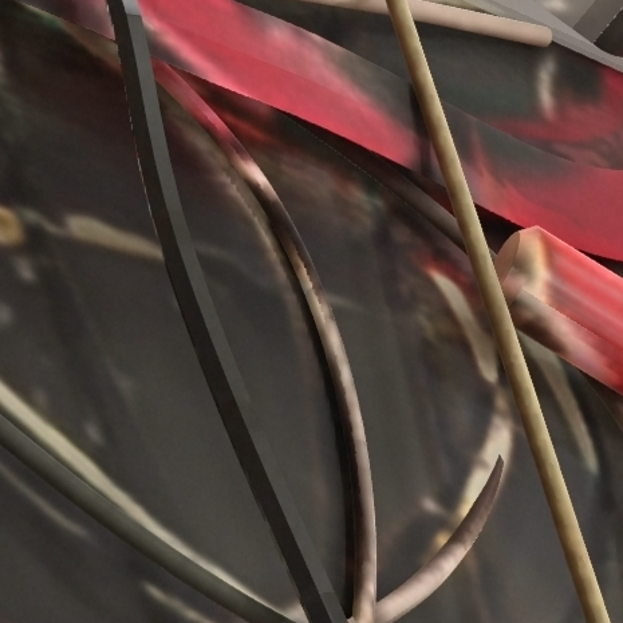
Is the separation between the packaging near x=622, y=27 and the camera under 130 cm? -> yep
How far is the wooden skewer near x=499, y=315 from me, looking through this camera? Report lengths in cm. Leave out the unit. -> 62.2
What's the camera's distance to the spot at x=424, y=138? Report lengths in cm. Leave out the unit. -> 65.5
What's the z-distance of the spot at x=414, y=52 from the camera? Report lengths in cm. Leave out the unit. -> 66.3
